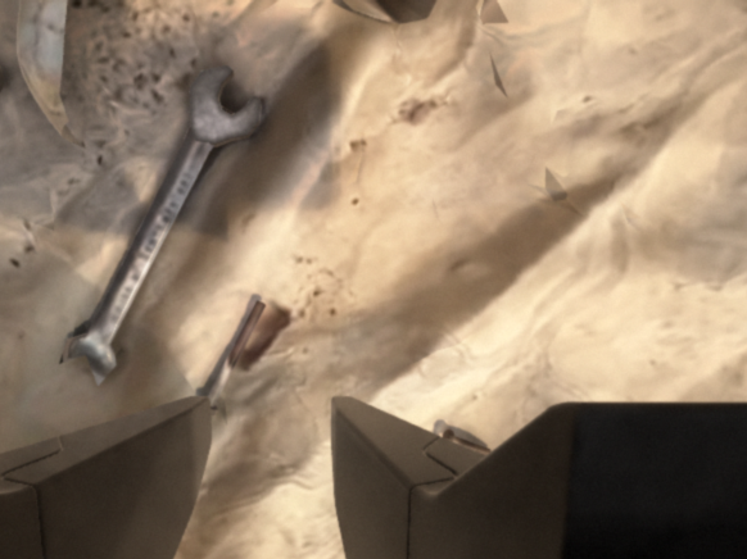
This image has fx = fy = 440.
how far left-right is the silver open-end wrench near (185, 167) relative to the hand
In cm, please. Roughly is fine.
Roughly 4 cm to the left.
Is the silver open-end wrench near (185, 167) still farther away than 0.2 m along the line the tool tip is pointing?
Nope.
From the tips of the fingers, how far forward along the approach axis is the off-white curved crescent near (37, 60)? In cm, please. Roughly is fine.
About 6 cm.
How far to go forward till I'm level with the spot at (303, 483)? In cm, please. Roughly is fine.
6 cm from the fingertips.
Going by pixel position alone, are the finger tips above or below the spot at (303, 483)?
In the photo, the finger tips are above the spot at (303, 483).
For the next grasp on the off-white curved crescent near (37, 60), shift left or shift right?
For the off-white curved crescent near (37, 60), it's left.
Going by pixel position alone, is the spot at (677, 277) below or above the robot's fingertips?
The spot at (677, 277) appears above the robot's fingertips in the picture.
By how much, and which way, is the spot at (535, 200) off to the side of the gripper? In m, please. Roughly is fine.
I'd say 0.09 m to the right.
